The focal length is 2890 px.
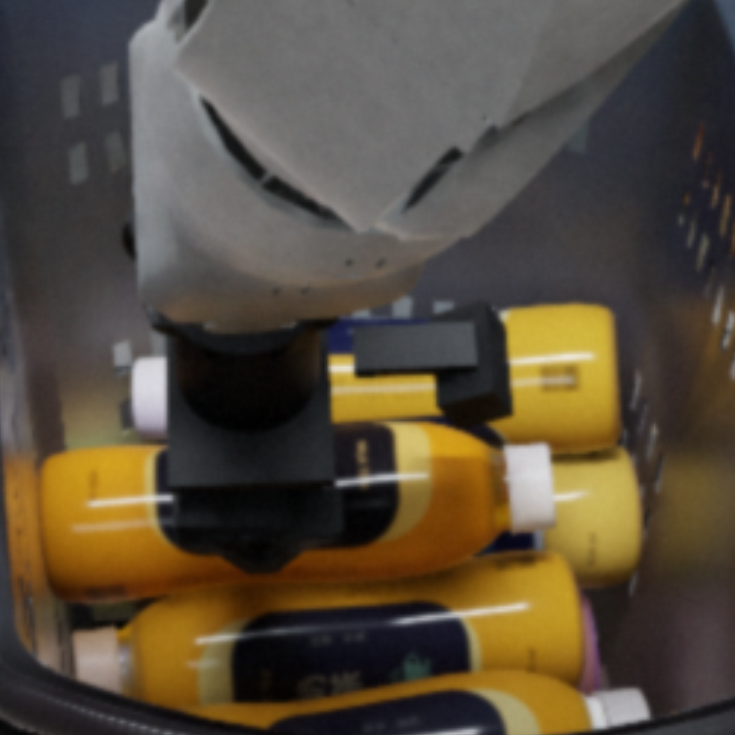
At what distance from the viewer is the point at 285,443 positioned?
3.711ft

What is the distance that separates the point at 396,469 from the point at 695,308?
0.146m

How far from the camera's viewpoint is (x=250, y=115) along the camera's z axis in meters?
0.599

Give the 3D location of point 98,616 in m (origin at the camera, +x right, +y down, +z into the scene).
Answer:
(-0.128, 0.118, 1.371)

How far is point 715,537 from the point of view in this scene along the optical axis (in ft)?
4.006

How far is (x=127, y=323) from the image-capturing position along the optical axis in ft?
4.371

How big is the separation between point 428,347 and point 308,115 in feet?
1.820

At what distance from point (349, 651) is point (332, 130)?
0.688m

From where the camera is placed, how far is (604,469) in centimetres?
132.1

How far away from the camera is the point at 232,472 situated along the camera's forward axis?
1.124 meters

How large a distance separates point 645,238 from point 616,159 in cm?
4.0

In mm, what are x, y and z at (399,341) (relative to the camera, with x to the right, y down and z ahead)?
(13, -10, 1138)

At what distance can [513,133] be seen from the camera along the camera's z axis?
573 mm

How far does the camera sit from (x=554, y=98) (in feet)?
1.873

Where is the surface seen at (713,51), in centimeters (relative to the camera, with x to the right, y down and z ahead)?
(14.5, -13.2, 121.4)

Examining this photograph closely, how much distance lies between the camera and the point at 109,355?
133.7cm
